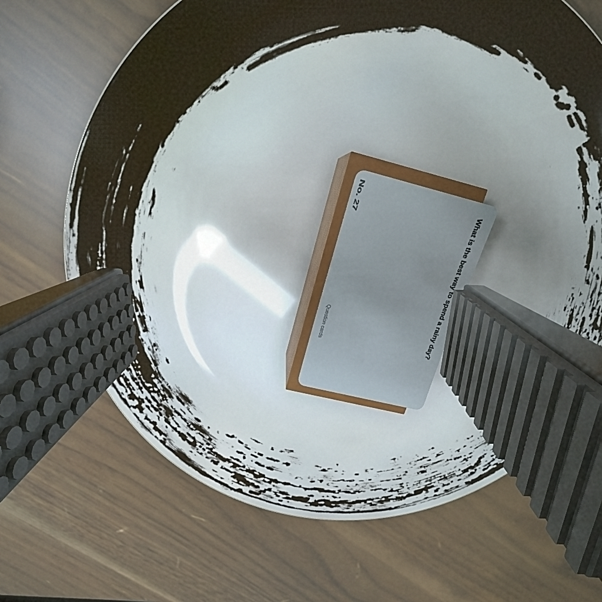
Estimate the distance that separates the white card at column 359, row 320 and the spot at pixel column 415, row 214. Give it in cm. 4.5
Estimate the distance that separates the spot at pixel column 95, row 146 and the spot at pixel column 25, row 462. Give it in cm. 13.8
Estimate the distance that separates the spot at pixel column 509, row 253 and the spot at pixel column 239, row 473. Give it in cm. 17.6
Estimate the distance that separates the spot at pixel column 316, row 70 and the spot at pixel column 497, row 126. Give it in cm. 8.2
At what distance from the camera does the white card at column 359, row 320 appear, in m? 0.156
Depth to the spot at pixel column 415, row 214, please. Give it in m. 0.145
